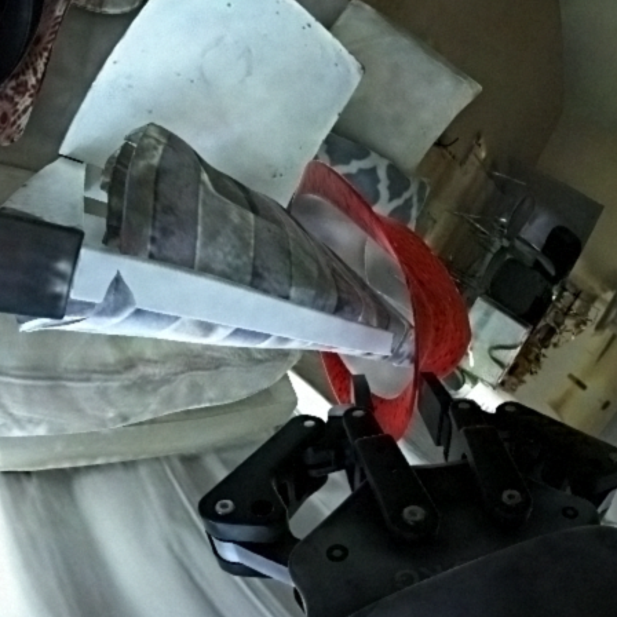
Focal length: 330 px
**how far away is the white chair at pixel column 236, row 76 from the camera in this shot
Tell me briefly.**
Depth: 0.280 m.

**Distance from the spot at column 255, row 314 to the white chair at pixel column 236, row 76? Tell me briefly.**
The distance is about 0.285 m.

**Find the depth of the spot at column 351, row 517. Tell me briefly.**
It's 0.071 m away.

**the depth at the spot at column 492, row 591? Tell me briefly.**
I'd estimate 0.026 m.

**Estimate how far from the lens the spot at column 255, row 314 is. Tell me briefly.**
0.137 m from the camera.

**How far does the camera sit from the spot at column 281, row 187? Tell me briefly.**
Its depth is about 0.383 m.

